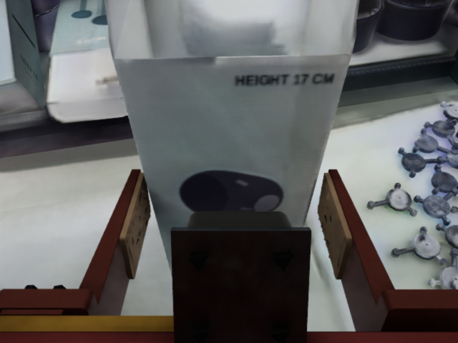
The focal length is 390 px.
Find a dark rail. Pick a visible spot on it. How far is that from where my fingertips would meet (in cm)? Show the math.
Where the fingertips would meet: pixel (234, 192), depth ~ 17.2 cm
Dark rail: pixel (444, 63), depth ~ 38.1 cm
Ahead = object depth - fingertip depth = 38.1 - 17.2 = 20.9 cm
Right of the fingertips ~ 20.7 cm
Down from the fingertips ~ -11.4 cm
Total distance = sqrt(ahead**2 + right**2 + down**2) = sqrt(20.9**2 + 20.7**2 + (-11.4)**2) = 31.5 cm
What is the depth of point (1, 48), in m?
0.316
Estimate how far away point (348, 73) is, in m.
0.367
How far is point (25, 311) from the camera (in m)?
0.103
